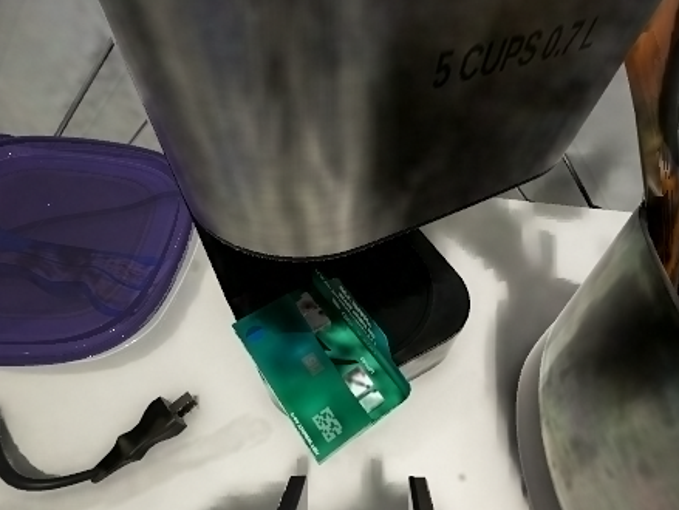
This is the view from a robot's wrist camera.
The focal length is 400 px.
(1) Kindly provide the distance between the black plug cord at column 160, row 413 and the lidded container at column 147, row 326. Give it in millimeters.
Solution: Roughly 51 millimeters.
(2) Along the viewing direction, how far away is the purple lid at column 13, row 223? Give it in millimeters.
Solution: 278 millimeters or so.
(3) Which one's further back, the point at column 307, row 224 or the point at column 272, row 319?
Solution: That's the point at column 272, row 319.
